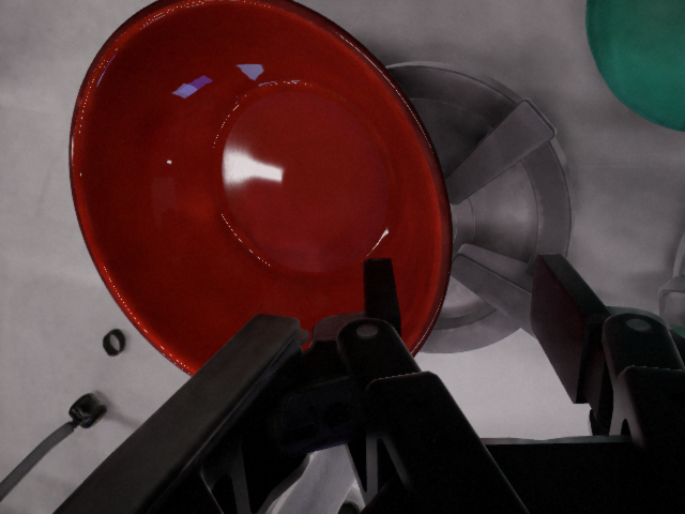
The camera sees the spot at pixel column 300, row 462 at a depth of 12.2 cm.
A straight line from the spot at pixel column 682, row 174 to the spot at pixel column 444, row 84 would be 9.6 cm long.
For the spot at pixel column 338, row 429 versus the spot at pixel column 682, row 174, the deeper object is the spot at pixel column 682, row 174.
